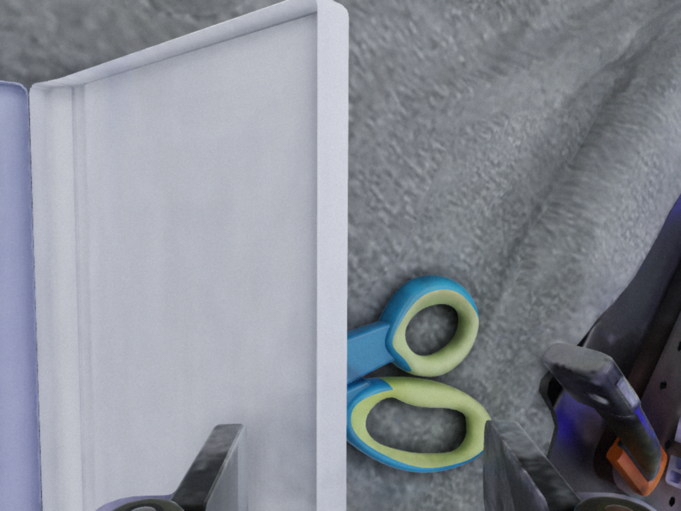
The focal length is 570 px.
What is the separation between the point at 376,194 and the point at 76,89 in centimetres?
12.2

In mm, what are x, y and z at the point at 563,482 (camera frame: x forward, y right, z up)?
(93, 36, -37)

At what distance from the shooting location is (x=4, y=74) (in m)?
0.182

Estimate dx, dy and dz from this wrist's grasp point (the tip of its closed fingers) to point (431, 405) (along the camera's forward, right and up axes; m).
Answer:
(0.129, 0.035, -0.021)

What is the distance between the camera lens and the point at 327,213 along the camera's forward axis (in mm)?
108

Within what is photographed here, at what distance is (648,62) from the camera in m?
0.315

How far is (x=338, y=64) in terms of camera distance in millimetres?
109

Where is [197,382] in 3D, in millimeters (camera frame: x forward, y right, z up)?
(146, -36, -32)

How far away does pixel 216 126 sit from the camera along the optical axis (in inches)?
5.35

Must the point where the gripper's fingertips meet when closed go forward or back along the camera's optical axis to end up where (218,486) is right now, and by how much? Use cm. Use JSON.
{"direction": "back", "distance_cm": 3.2}

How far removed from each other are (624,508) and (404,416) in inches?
7.41

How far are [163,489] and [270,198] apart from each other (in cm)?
9.1

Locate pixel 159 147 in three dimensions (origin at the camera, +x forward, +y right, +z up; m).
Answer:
(0.152, -0.048, 0.029)

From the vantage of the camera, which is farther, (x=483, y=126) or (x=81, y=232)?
(x=483, y=126)

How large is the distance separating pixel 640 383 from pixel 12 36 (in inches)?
13.27

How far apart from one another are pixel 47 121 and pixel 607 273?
0.850ft

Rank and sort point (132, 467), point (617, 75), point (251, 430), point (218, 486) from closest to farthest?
point (218, 486)
point (251, 430)
point (132, 467)
point (617, 75)

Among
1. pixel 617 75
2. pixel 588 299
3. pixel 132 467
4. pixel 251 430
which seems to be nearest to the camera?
pixel 251 430

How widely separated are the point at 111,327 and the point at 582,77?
0.261 metres

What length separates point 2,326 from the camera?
0.185 m

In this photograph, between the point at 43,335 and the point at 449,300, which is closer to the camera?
the point at 43,335

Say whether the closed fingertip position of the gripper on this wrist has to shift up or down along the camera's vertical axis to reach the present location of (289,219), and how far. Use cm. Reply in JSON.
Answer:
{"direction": "up", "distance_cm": 5.3}

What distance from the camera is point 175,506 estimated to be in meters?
0.081

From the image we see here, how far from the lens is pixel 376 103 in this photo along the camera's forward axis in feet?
0.798

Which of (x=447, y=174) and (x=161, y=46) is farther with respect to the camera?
(x=447, y=174)

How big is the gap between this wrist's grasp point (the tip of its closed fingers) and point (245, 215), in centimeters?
6.1

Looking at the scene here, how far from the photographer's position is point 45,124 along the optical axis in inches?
7.28
